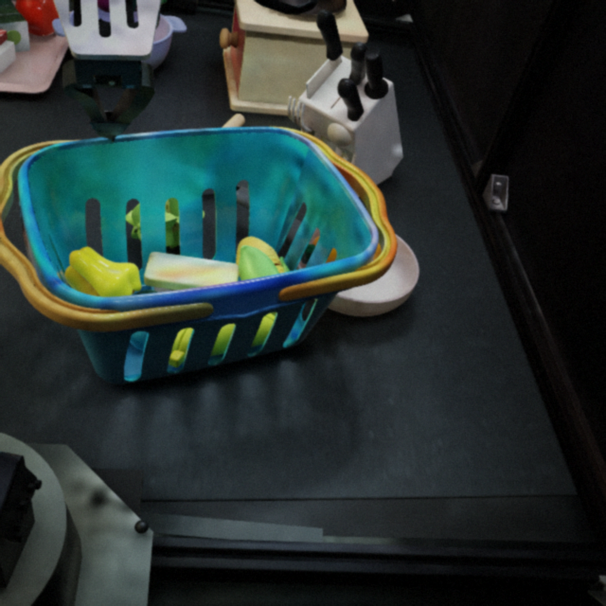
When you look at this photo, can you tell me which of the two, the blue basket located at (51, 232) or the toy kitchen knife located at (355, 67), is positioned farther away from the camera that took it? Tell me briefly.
Probably the toy kitchen knife.
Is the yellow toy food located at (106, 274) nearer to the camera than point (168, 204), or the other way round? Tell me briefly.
The yellow toy food located at (106, 274), it seems.
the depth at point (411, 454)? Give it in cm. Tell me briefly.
Looks like 53.8 cm.
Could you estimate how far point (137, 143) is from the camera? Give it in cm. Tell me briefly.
About 55.1 cm.
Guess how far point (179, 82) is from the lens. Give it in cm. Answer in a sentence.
It's roughly 87.3 cm from the lens.
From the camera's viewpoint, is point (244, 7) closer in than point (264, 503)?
No
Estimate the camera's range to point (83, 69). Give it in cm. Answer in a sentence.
Point (83, 69) sits about 38.5 cm away.
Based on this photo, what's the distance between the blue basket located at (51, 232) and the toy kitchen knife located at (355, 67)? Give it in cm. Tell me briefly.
Around 31.5 cm.
